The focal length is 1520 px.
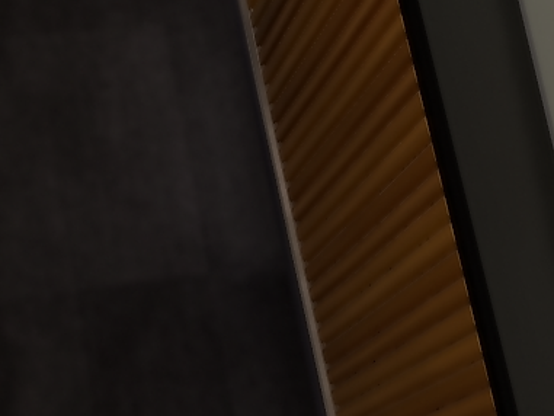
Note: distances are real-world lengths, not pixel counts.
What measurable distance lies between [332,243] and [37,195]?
23.06 inches

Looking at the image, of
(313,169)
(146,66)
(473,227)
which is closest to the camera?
(473,227)

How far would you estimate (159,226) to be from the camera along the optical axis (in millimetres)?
2831

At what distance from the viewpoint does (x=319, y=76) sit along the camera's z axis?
2.512 m

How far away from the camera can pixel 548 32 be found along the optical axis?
64.04 inches

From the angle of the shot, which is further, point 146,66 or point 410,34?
point 146,66

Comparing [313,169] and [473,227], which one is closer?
[473,227]

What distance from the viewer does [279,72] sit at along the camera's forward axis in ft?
8.968

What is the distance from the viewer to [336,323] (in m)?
2.615

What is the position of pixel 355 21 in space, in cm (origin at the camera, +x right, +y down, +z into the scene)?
(11.9, -28.2, 229.9)

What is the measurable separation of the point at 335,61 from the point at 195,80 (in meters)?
0.560

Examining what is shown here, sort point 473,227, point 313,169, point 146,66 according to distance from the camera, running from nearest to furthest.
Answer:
point 473,227 → point 313,169 → point 146,66

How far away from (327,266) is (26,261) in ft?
1.829

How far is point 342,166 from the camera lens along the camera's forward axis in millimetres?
2462

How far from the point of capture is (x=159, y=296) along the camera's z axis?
2.795 m

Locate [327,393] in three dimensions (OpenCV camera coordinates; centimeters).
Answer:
(9.1, 33.1, 271.9)

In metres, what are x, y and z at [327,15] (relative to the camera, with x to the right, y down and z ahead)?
(0.081, -0.308, 2.430)

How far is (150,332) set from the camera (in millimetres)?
2773

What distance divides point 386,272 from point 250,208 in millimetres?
587

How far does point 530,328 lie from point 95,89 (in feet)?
4.082

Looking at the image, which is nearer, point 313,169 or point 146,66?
point 313,169

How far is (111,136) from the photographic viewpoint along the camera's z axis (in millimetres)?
2858

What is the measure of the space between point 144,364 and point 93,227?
0.888 ft
